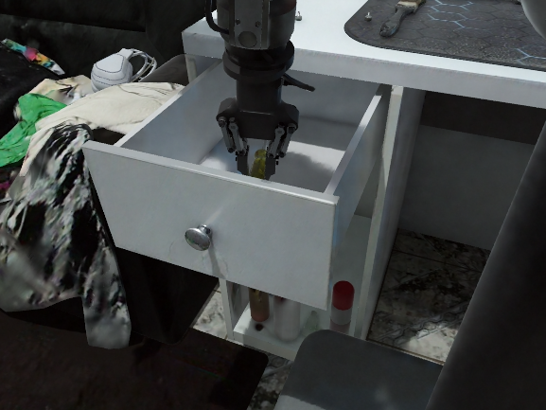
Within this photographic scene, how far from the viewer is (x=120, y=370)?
3.812 ft

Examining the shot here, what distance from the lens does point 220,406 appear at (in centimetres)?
108.5

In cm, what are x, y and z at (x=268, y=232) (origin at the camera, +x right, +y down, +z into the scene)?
(-0.5, 3.1, 50.8)

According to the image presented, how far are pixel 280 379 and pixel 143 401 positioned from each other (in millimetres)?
337

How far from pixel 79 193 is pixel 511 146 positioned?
1.092 m

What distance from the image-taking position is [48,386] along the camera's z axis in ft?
3.715

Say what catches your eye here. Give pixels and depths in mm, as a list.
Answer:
- black handled paint brush [401, 7]: 751 mm
- light grey headphones [119, 67]: 1074 mm

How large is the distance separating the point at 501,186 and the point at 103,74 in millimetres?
1118

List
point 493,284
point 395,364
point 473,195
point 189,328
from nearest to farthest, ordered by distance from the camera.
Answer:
point 493,284
point 395,364
point 189,328
point 473,195

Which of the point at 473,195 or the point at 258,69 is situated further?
the point at 473,195

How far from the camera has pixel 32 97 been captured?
1172 mm

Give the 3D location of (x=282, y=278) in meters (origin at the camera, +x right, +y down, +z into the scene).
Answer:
(0.011, 0.089, 0.548)

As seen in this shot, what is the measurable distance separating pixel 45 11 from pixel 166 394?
3.587 feet

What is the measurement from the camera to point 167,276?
3.497 feet

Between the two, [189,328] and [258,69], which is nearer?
[258,69]

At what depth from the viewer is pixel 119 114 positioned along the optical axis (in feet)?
2.961

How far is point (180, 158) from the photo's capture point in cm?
71.5

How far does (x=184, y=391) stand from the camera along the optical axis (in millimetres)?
1116
